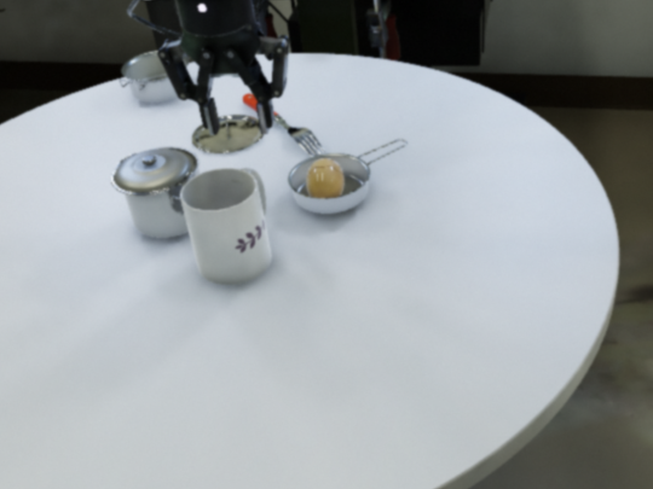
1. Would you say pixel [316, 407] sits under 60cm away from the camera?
No.
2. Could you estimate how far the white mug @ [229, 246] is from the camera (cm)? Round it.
Approx. 88cm.
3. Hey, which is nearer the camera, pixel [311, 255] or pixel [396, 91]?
Pixel [311, 255].
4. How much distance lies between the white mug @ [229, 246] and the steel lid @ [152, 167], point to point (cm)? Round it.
Approx. 16cm.
